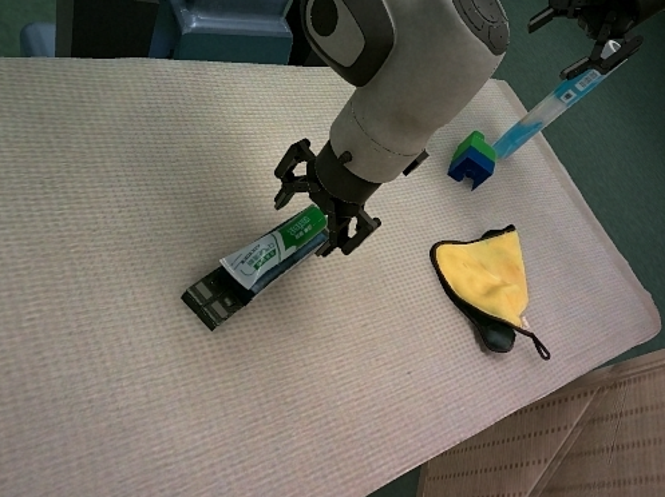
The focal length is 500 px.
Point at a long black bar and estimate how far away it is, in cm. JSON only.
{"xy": [217, 302], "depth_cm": 64.9}
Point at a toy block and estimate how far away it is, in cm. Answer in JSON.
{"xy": [468, 162], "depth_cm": 101.4}
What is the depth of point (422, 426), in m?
0.72
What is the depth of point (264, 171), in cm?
81.1
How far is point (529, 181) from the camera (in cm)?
114.1
